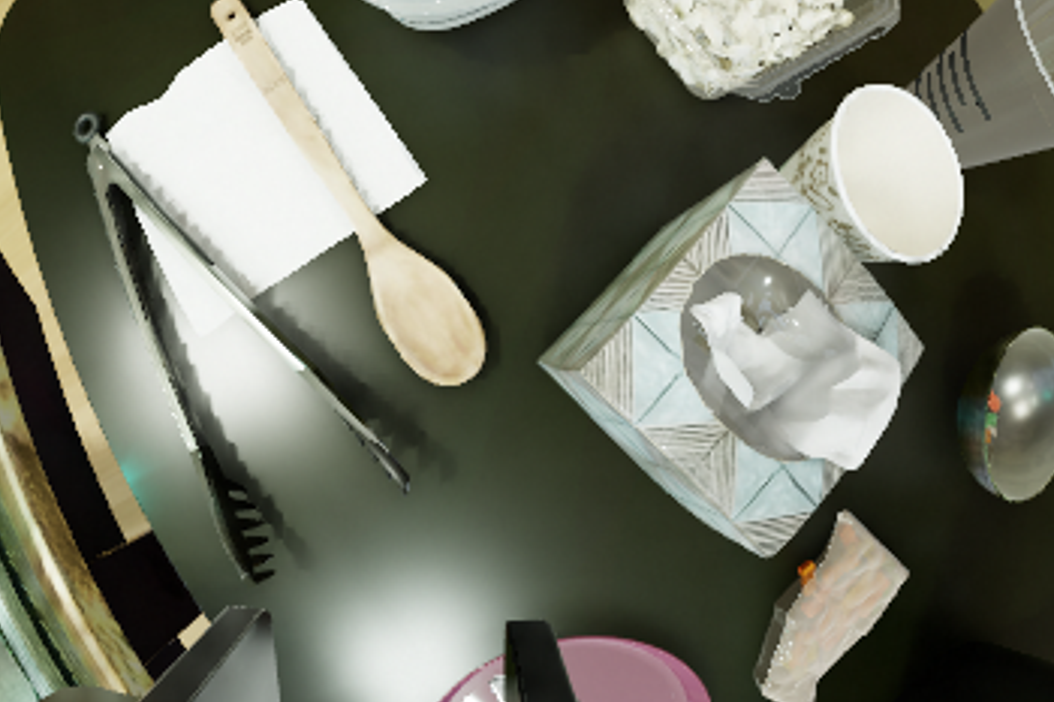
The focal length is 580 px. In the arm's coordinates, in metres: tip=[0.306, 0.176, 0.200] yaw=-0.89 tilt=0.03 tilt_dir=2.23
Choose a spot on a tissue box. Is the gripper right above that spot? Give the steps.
Tissue box: at (745, 456)
Spot straight below the gripper: (452, 437)
Gap right in the picture ≈ 0.111 m
Gap up in the picture ≈ 0.009 m, after correcting for the viewing angle (in raw pixels, the point is below the landing spot)
Picture right, in the arm's axes = (cos(yaw), sin(yaw)) = (cos(-0.89), sin(-0.89)) = (0.629, -0.777)
Picture up, in the arm's axes = (-sin(yaw), cos(yaw)) = (0.777, 0.629)
Move = gap right × picture right + gap up × picture up = 0.111 × (0.629, -0.777) + 0.009 × (0.777, 0.629) = (0.077, -0.081) m
New position = tip + move = (0.306, 0.176) + (0.077, -0.081) = (0.383, 0.095) m
Distance to move = √(0.077² + (-0.081)²) = 0.112 m
Lined up (within 0.02 m)? 0.112 ≥ 0.02, so no
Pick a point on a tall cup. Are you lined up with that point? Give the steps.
Tall cup: at (1013, 85)
Spot straight below the gripper: (452, 437)
Gap right in the picture ≈ 0.283 m
Gap up in the picture ≈ 0.166 m
Picture right, in the arm's axes = (cos(yaw), sin(yaw)) = (cos(-0.89), sin(-0.89)) = (0.629, -0.777)
Picture up, in the arm's axes = (-sin(yaw), cos(yaw)) = (0.777, 0.629)
Move = gap right × picture right + gap up × picture up = 0.283 × (0.629, -0.777) + 0.166 × (0.777, 0.629) = (0.307, -0.115) m
New position = tip + move = (0.306, 0.176) + (0.307, -0.115) = (0.613, 0.061) m
Distance to move = √(0.307² + (-0.115)²) = 0.328 m
Lined up (within 0.02 m)? 0.328 ≥ 0.02, so no
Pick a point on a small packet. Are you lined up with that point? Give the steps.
Small packet: at (802, 616)
Spot straight below the gripper: (452, 437)
Gap right in the picture ≈ 0.209 m
Gap up in the picture ≈ -0.119 m
Picture right, in the arm's axes = (cos(yaw), sin(yaw)) = (cos(-0.89), sin(-0.89)) = (0.629, -0.777)
Picture up, in the arm's axes = (-sin(yaw), cos(yaw)) = (0.777, 0.629)
Move = gap right × picture right + gap up × picture up = 0.209 × (0.629, -0.777) + (-0.119) × (0.777, 0.629) = (0.039, -0.237) m
New position = tip + move = (0.306, 0.176) + (0.039, -0.237) = (0.345, -0.061) m
Distance to move = √(0.039² + (-0.237)²) = 0.240 m
Lined up (within 0.02 m)? 0.240 ≥ 0.02, so no
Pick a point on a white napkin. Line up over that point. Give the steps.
White napkin: at (260, 227)
Spot straight below the gripper: (452, 437)
Gap right in the picture ≈ -0.115 m
Gap up in the picture ≈ 0.122 m
Picture right, in the arm's axes = (cos(yaw), sin(yaw)) = (cos(-0.89), sin(-0.89)) = (0.629, -0.777)
Picture up, in the arm's axes = (-sin(yaw), cos(yaw)) = (0.777, 0.629)
Move = gap right × picture right + gap up × picture up = -0.115 × (0.629, -0.777) + 0.122 × (0.777, 0.629) = (0.022, 0.166) m
New position = tip + move = (0.306, 0.176) + (0.022, 0.166) = (0.328, 0.342) m
Distance to move = √(0.022² + 0.166²) = 0.167 m
Lined up to begin with (within 0.02 m)? 0.167 ≥ 0.02, so no
